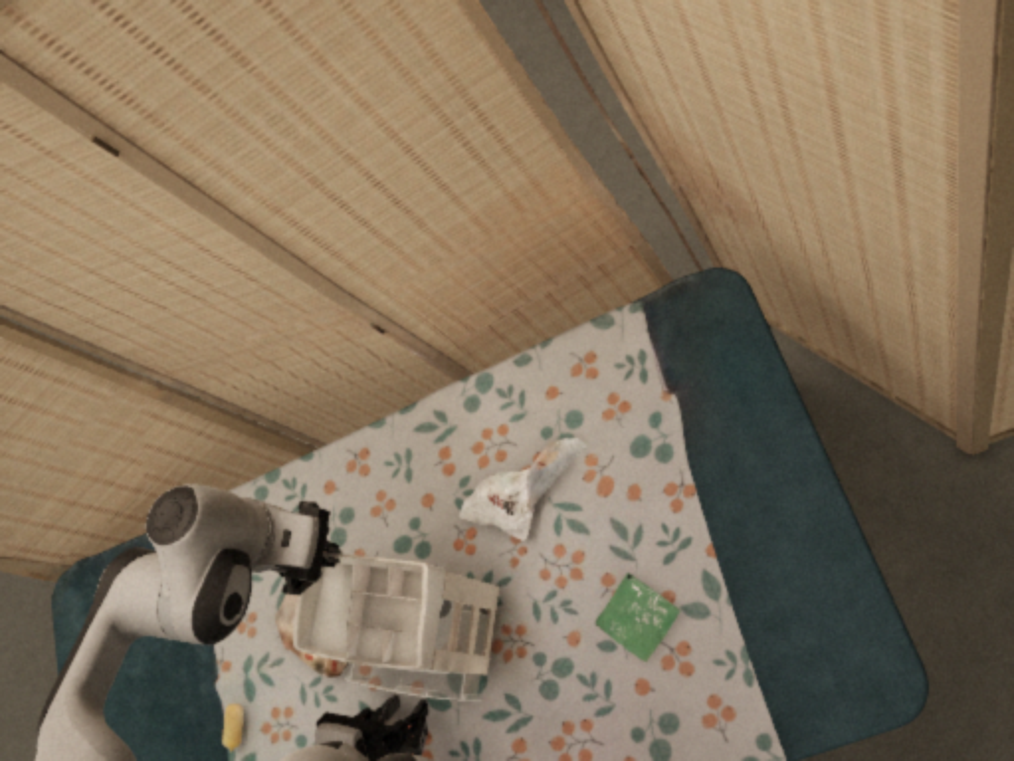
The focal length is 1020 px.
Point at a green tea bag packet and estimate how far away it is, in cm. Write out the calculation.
Pixel: (640, 619)
Edges: (610, 599), (665, 636)
Size in pixels = sqrt((665 - 610)^2 + (636 - 599)^2) = 66 px
Real size ≈ 9.7 cm
Distance from the camera = focal length * real size / size in pixels = 1020 * 9.7 / 66 = 149.9 cm
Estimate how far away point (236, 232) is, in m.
1.318
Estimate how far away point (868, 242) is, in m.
1.389
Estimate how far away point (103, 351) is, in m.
1.662
